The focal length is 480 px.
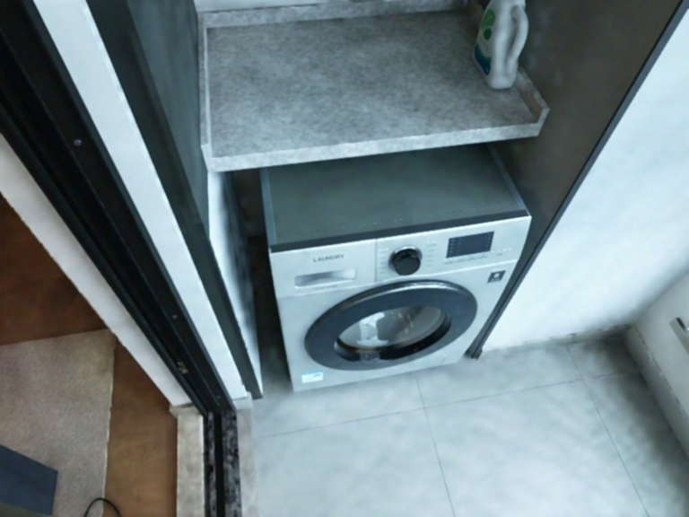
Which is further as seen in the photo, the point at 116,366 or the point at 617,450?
the point at 116,366

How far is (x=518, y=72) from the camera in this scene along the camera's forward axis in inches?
45.86

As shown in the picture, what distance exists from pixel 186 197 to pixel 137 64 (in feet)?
0.842

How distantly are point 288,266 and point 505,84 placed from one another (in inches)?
27.04

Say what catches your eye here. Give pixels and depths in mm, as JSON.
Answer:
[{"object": "washer programme knob", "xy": [408, 259], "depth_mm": 1064}, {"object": "white detergent bottle", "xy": [501, 47], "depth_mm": 1122}, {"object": "washing machine", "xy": [385, 325], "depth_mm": 1302}]

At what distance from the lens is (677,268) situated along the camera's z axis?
1483 millimetres

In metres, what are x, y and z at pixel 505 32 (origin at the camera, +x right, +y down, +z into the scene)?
(0.369, -0.517, 1.107)

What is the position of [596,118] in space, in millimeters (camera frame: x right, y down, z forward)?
(490, -272, 940)

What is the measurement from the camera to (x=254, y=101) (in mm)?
1136

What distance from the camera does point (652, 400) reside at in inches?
67.71

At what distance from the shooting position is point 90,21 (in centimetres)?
56.1

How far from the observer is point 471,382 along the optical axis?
5.713 ft

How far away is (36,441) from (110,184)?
50.61 inches

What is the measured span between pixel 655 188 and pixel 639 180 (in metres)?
0.072

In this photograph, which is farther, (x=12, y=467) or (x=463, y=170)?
(x=12, y=467)

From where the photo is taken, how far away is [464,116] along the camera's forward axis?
1.124m

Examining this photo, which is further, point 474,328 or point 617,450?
point 617,450

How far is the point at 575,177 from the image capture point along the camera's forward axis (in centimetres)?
102.9
